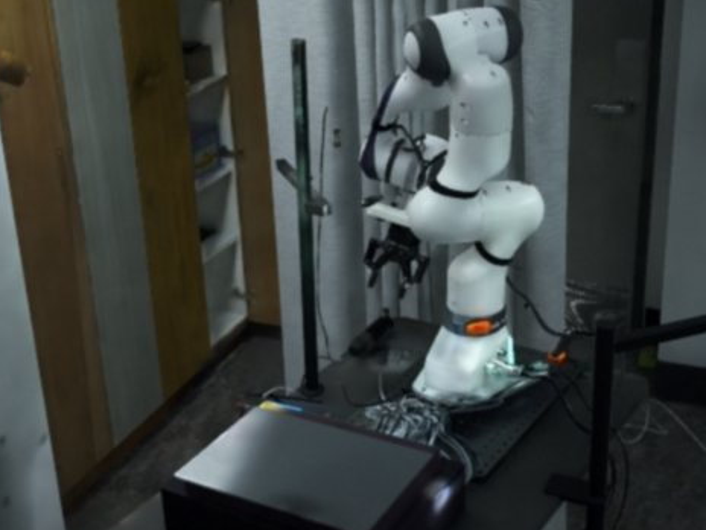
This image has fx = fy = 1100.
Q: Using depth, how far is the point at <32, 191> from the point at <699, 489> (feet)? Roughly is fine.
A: ~7 ft.
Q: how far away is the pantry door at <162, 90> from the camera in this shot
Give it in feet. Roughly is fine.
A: ~12 ft.
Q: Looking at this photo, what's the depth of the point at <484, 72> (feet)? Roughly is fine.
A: ~6 ft.
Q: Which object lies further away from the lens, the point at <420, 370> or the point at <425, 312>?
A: The point at <425, 312>.
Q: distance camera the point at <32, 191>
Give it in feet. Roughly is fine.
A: ~10 ft.
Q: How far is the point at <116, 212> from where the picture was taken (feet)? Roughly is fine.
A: ~11 ft.
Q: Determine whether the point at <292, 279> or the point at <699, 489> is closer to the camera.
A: The point at <292, 279>.
